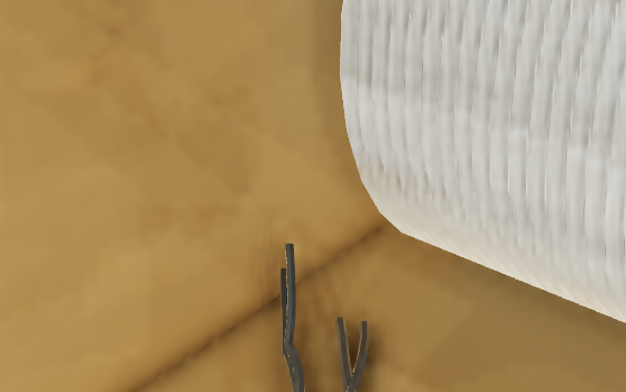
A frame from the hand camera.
Relative to the camera, the surface at (62, 67) sits at a depth of 279 mm.
For the surface at (586, 67) versus the surface at (486, 347), the deeper object is the surface at (486, 347).
In this image, the depth of the surface at (587, 257) is roughly 285 mm.
From the camera's viewpoint, the farther of the surface at (374, 237) and the surface at (259, 179) is the surface at (374, 237).
The surface at (210, 380) lies at roughly 346 mm from the camera.
